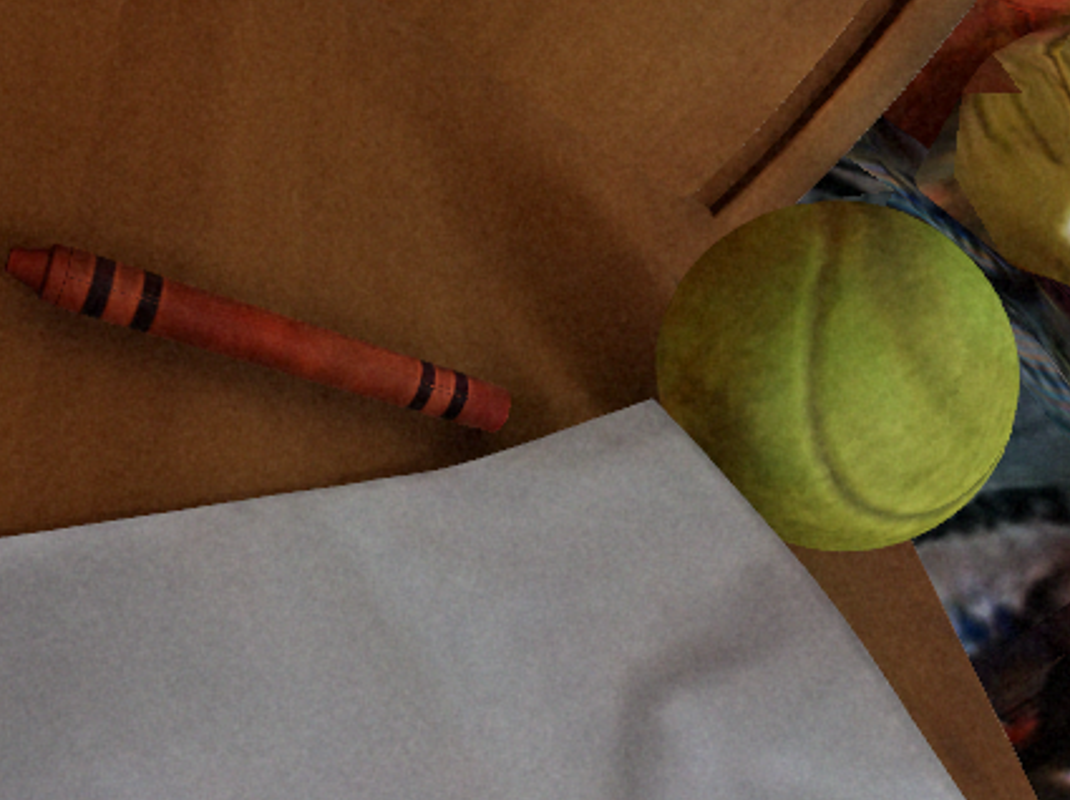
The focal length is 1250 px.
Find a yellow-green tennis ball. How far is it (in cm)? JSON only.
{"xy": [809, 368], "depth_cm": 19.7}
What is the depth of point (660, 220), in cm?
31.9
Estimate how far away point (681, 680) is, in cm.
16.3
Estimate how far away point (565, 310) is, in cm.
24.5
